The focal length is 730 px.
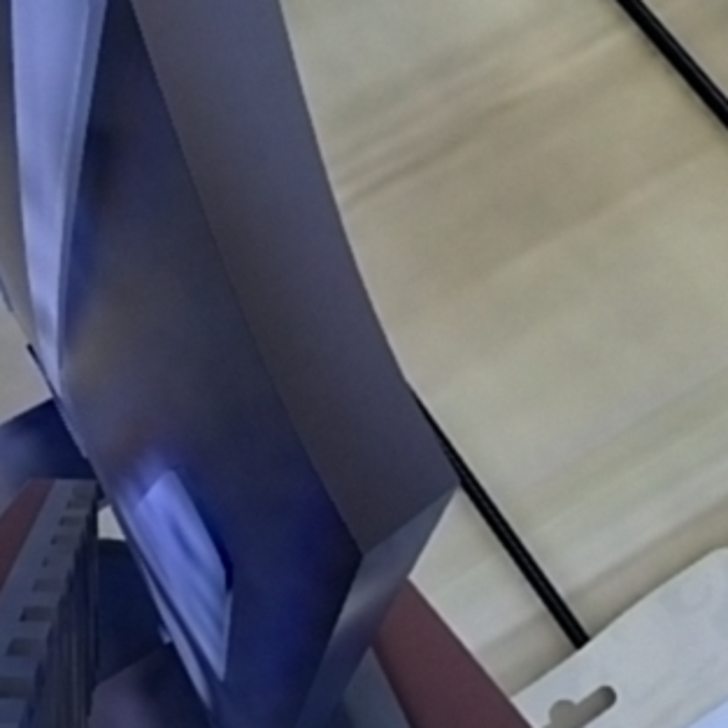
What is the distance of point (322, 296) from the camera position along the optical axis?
0.065 feet

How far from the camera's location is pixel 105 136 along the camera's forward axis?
0.067ft

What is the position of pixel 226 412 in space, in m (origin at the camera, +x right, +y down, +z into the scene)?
(-0.004, 0.002, 0.022)

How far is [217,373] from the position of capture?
0.82 inches

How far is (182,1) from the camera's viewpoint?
1.9 centimetres

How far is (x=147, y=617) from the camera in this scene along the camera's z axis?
12.0 cm

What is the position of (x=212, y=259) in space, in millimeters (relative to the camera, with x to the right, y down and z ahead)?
(-4, -2, 18)

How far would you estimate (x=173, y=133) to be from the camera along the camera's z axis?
0.056ft

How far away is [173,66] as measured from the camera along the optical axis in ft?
0.069

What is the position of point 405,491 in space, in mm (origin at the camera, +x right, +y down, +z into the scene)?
(1, 4, 20)

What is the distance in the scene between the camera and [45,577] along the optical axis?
0.145 feet

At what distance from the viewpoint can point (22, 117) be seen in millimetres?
23
